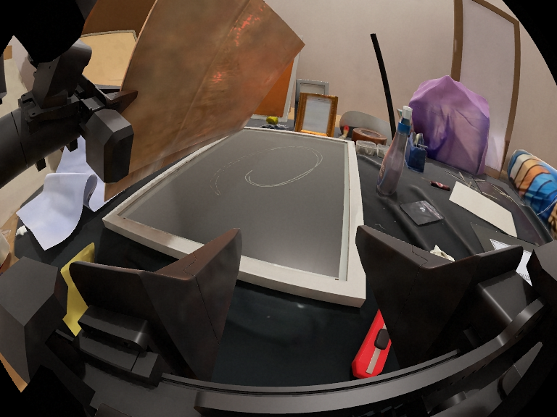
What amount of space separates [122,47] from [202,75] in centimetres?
73.7

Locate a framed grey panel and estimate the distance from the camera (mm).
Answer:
(304,178), 463 mm

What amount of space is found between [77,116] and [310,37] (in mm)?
1431

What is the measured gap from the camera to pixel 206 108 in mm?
409

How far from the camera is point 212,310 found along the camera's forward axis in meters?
0.069

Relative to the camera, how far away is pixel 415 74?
939 millimetres

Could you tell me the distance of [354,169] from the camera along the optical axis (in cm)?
51.3

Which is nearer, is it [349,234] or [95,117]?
[95,117]

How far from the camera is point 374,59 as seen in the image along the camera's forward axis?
100.3cm

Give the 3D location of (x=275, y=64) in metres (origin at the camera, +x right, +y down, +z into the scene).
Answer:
(-0.009, -0.402, 0.519)

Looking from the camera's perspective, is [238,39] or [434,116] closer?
[238,39]

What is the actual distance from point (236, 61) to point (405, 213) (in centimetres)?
45.8

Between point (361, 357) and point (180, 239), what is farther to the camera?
point (180, 239)

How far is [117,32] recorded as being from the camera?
0.525 metres

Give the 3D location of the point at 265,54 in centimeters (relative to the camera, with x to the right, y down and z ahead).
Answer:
(-3.1, -35.8, 42.0)

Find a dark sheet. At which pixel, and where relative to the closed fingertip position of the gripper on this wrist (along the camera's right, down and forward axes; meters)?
[521, 225], offset (0.754, 0.039, 0.267)

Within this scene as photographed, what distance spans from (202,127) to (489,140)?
118.9cm

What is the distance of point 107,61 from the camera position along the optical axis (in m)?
0.519

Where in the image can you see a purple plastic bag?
(445, 100)

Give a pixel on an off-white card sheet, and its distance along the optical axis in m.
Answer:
[468,201], 0.463 m

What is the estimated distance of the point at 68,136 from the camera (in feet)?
0.416
